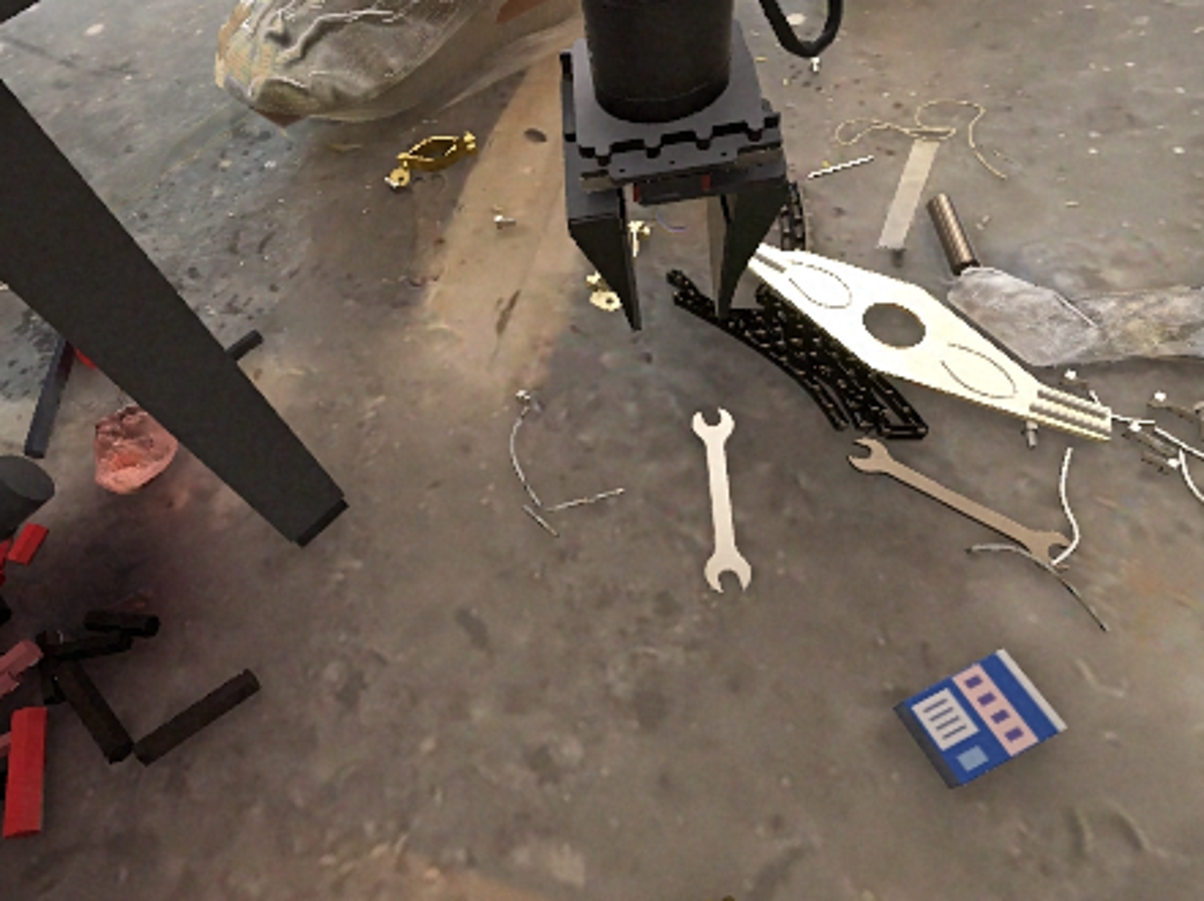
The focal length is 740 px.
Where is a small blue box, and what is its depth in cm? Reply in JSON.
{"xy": [976, 711], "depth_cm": 33.6}
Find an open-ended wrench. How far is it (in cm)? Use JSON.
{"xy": [724, 547], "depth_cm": 40.7}
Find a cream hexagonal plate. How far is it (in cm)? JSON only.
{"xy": [981, 369], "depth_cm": 42.6}
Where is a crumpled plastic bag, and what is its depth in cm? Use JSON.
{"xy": [1016, 318], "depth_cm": 44.1}
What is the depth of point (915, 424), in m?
0.421
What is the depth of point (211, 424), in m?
0.342
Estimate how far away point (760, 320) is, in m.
0.473
